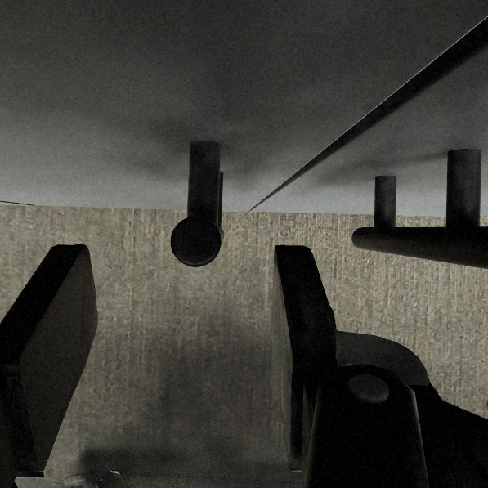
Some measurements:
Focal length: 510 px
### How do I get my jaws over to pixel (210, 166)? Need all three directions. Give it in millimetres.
right by 4, up by 11, forward by 51

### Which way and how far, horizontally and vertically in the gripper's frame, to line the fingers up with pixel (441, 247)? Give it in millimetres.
right by 76, down by 14

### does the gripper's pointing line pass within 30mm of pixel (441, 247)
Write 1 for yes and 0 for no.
0

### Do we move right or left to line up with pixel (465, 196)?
right

